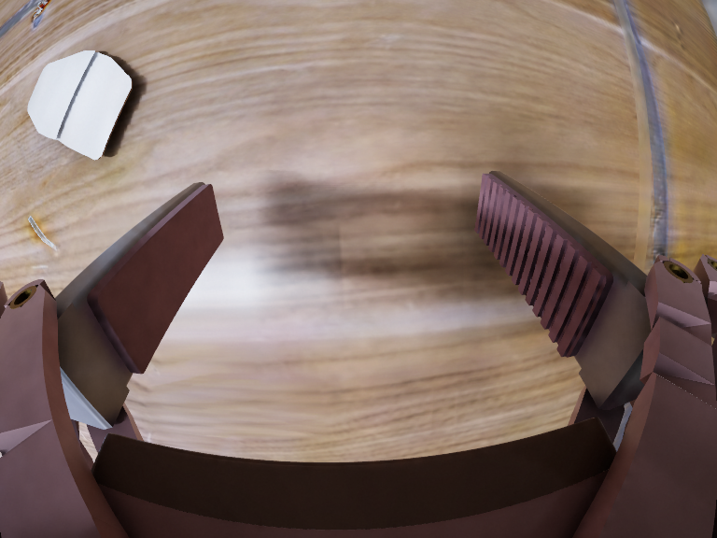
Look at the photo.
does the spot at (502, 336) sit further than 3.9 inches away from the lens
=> yes
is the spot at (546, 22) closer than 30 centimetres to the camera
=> yes
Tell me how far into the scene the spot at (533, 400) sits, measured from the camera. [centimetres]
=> The camera is separated from the spot at (533, 400) by 14.2 centimetres.
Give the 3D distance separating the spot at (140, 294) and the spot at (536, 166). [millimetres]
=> distance from the spot at (140, 294) to the spot at (536, 166) is roughly 151 millimetres
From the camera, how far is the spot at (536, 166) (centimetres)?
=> The distance from the camera to the spot at (536, 166) is 12.2 centimetres.
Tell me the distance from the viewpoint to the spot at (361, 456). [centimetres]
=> The range from the camera to the spot at (361, 456) is 14.1 centimetres.
